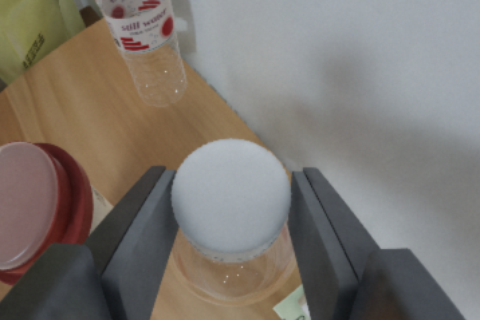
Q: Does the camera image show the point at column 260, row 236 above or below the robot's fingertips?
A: below
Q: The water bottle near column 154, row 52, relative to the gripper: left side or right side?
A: left
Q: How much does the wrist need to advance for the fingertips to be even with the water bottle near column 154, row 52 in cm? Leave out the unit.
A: 22.2
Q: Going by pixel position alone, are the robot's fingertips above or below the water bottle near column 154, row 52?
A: below
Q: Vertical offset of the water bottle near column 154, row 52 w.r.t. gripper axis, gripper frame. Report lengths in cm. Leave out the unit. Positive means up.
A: +5.0
